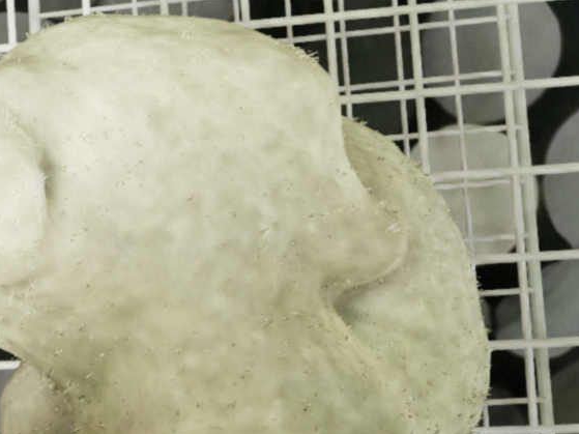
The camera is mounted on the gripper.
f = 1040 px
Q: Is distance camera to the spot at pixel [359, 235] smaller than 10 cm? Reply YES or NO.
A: NO
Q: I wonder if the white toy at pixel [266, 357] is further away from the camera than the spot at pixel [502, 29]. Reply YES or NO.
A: NO
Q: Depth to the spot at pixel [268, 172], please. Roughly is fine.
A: 17 cm
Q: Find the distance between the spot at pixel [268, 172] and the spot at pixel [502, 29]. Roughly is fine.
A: 18 cm
